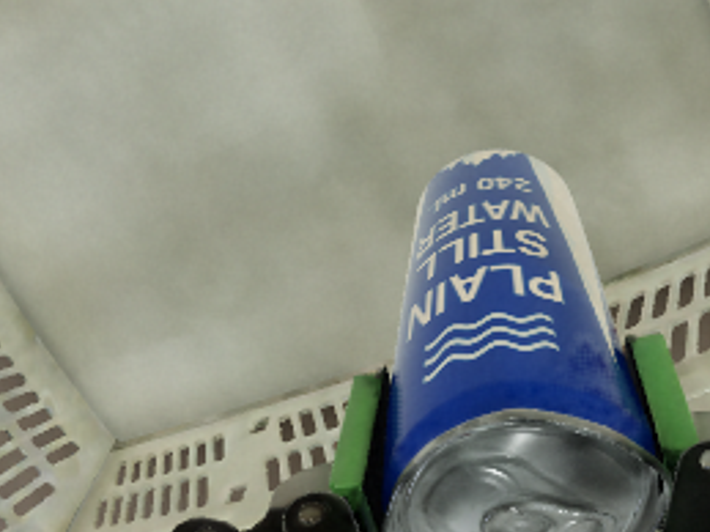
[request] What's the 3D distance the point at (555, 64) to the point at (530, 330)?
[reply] Straight line: 16.0 centimeters.
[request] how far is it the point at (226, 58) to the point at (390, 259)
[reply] It comes to 10.8 centimeters.
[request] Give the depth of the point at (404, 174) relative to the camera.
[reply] I'd say 29.0 centimeters.
